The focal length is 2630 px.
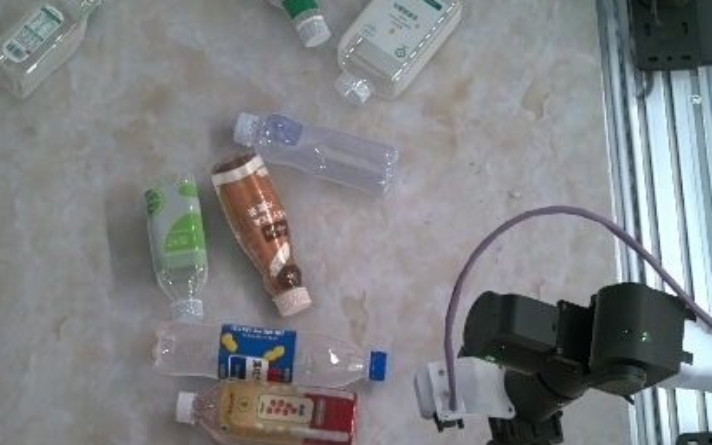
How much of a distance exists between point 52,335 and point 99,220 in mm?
135

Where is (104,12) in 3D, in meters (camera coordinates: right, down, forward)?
(-0.273, -0.228, 2.866)

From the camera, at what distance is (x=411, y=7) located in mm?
2817

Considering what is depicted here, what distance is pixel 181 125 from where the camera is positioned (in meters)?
2.82

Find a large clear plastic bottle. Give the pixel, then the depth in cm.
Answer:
(397,12), 281.4 cm

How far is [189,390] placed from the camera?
270.9 cm

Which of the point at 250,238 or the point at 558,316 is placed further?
the point at 250,238

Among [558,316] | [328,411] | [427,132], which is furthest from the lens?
[427,132]

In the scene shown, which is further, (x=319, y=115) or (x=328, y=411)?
(x=319, y=115)

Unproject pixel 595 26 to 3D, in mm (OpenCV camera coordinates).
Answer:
(259, -212, 2869)

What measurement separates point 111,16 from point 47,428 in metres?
0.47

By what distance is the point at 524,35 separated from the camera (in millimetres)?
2864

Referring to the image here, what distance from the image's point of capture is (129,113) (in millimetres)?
2823

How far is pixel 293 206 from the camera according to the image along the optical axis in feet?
9.14

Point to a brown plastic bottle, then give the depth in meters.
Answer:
(269, 241), 2.718 meters

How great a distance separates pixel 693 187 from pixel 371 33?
1.243 ft

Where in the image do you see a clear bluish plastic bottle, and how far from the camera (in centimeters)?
(373, 170), 274.7 centimeters

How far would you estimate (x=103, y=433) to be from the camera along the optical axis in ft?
8.83

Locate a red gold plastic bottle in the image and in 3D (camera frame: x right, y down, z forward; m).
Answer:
[284,406], at (-0.071, 0.184, 2.637)

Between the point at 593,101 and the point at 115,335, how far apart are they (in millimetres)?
572

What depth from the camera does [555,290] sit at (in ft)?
9.04
